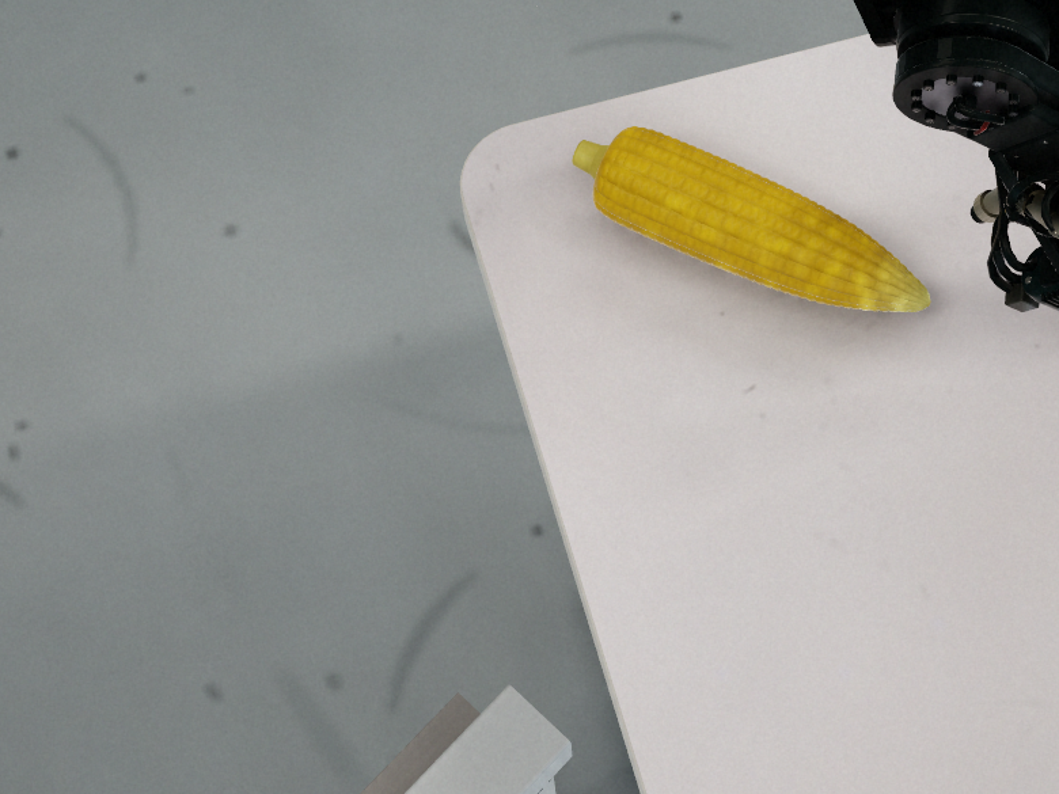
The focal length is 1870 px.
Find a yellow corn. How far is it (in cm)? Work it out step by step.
Position in the image: (766, 228)
Opposite edges: (575, 150), (929, 304)
Apparent size = sqrt((929 - 575)^2 + (304 - 150)^2) = 386 px
Real size ≈ 19.5 cm
Depth = focal length * real size / apparent size = 1870 * 19.5 / 386 = 94.5 cm
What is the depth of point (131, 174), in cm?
182.6
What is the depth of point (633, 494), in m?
0.923
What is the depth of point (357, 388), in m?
1.744
